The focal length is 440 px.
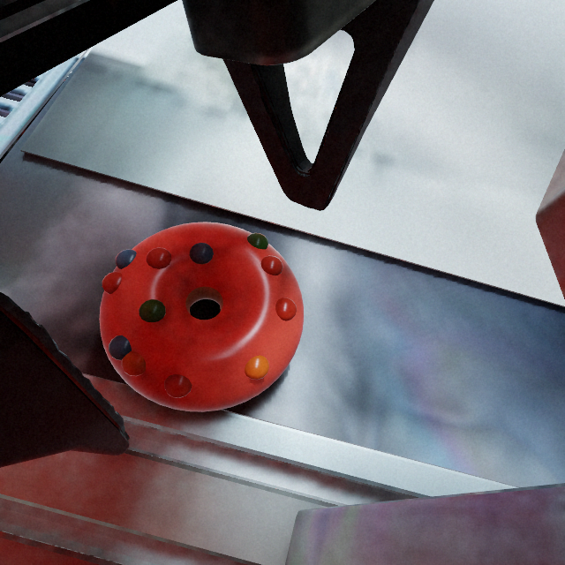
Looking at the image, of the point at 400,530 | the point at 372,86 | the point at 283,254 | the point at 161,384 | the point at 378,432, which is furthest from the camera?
the point at 283,254

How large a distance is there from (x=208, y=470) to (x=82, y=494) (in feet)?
0.125

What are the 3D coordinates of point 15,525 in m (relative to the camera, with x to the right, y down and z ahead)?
(-0.083, 0.076, 0.138)

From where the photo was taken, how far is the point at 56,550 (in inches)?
5.08

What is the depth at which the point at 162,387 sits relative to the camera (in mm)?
131

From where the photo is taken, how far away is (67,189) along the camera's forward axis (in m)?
0.185

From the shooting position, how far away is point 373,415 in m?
0.155

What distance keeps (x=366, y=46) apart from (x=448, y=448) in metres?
0.129

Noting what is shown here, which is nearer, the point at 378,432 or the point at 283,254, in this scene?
the point at 378,432

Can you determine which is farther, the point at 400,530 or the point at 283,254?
the point at 283,254

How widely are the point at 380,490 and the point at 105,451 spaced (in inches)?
3.81

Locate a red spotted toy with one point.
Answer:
(153, 307)

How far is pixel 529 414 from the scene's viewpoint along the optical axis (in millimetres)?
162

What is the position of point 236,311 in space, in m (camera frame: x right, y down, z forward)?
(-0.015, 0.009, 0.142)

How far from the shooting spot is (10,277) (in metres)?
0.164

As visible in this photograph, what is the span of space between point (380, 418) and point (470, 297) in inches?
2.63

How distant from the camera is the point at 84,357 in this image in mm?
153

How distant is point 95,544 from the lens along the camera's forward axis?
0.137 m
